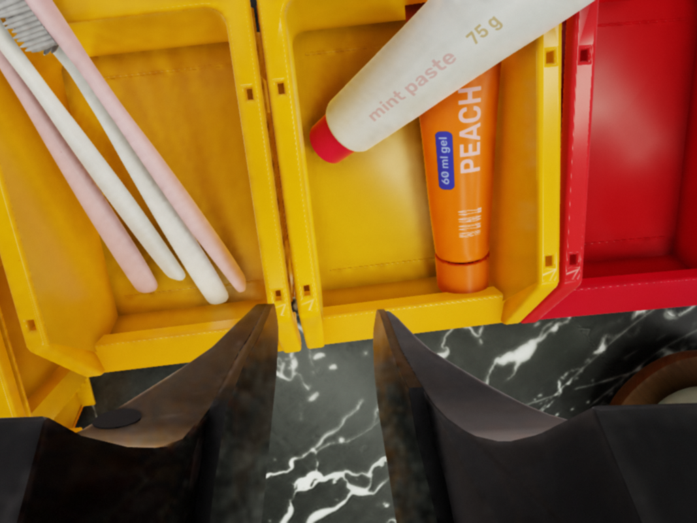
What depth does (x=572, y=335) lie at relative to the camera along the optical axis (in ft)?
1.11

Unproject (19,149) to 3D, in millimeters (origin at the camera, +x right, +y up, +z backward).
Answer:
(-144, 49, -221)

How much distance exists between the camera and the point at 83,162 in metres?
0.22

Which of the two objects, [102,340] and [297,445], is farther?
[297,445]

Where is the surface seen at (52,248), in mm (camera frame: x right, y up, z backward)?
(-140, 6, -239)

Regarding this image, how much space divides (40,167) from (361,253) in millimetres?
172

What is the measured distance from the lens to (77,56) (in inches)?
7.12

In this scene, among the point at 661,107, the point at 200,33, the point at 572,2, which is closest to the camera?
the point at 572,2

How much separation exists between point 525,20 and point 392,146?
0.358 feet

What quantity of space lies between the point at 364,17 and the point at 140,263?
6.83 inches

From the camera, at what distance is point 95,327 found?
0.901 feet

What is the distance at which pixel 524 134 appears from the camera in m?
0.23

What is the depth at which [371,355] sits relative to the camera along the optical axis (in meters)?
0.33

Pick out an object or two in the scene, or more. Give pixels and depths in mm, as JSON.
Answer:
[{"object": "pink toothbrush", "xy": [42, 16], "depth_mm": 167}, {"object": "white toothbrush", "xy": [170, 266], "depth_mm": 283}, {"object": "white toothpaste tube", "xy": [469, 46], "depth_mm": 202}]

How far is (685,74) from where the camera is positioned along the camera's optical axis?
298 millimetres

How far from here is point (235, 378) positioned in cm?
9.2

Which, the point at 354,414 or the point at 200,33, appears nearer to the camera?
the point at 200,33

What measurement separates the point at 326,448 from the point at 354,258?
0.13 m
